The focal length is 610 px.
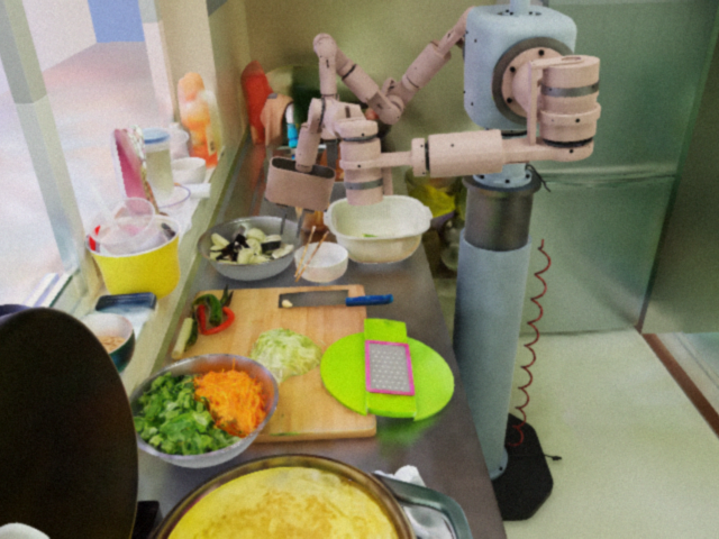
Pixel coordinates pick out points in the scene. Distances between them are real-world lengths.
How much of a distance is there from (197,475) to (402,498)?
0.345m

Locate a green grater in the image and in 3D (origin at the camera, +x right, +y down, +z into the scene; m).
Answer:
(348, 365), at (-0.020, 0.181, 1.150)

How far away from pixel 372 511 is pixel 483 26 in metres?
0.916

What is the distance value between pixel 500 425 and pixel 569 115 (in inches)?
41.91

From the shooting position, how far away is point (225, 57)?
205.4 centimetres

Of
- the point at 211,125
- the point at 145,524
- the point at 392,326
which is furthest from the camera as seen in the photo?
the point at 211,125

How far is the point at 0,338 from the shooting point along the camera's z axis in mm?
594

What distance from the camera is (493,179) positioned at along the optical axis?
1.413m

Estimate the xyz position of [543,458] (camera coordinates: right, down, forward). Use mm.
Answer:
(572, 589, 1905)

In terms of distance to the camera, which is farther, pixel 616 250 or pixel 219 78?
pixel 616 250

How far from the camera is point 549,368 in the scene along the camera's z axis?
232.8 centimetres

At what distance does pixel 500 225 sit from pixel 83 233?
2.941 ft

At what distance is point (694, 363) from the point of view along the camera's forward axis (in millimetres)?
2330

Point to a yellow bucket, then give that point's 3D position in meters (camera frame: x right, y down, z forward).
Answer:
(123, 237), at (-0.437, -0.059, 1.128)

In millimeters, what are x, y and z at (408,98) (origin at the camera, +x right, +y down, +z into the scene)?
(149, -520, 1857)

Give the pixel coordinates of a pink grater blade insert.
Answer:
(397, 367)

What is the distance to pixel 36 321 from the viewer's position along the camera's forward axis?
25.83 inches

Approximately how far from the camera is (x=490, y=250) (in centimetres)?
146.9

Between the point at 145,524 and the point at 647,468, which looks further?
the point at 647,468

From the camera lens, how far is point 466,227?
1508mm
